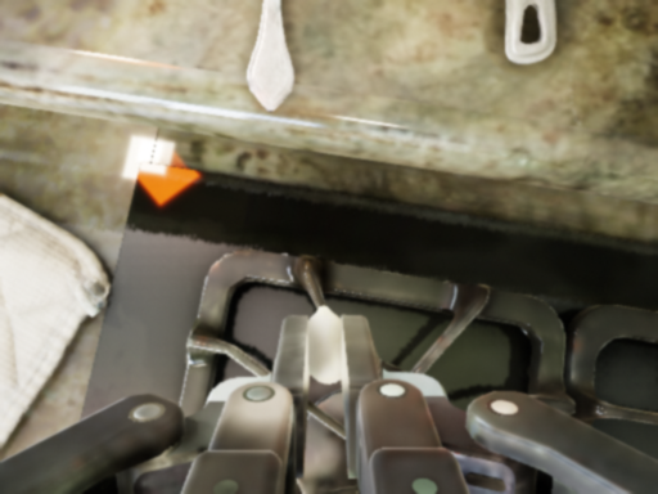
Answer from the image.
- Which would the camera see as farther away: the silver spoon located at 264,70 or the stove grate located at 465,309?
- The stove grate
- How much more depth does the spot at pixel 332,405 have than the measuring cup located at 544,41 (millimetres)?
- Approximately 113 mm
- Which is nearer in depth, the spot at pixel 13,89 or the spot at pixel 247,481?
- The spot at pixel 247,481
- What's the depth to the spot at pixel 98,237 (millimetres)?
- Approximately 372 mm
